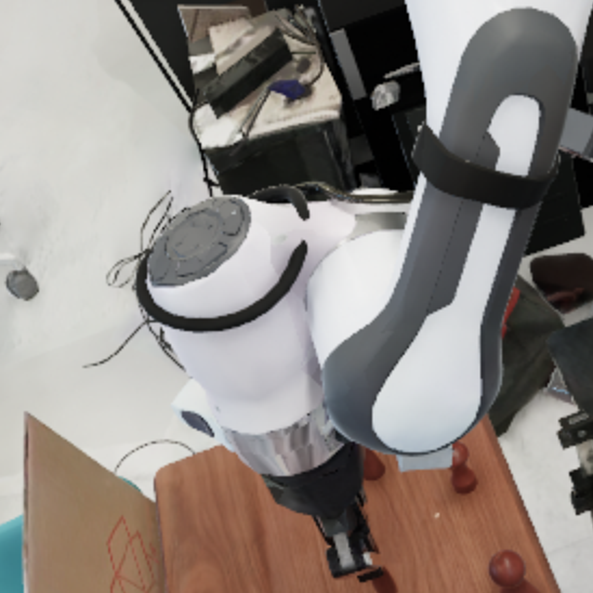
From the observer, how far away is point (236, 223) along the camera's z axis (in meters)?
0.641

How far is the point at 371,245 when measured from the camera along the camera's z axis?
0.644 meters

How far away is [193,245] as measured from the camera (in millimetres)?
646

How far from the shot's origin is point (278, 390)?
0.685 metres

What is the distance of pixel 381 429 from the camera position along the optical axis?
59.7 centimetres

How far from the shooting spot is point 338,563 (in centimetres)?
77.2

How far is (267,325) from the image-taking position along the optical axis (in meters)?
0.653

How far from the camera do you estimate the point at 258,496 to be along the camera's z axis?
109.4 cm

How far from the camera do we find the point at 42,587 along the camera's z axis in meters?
0.918
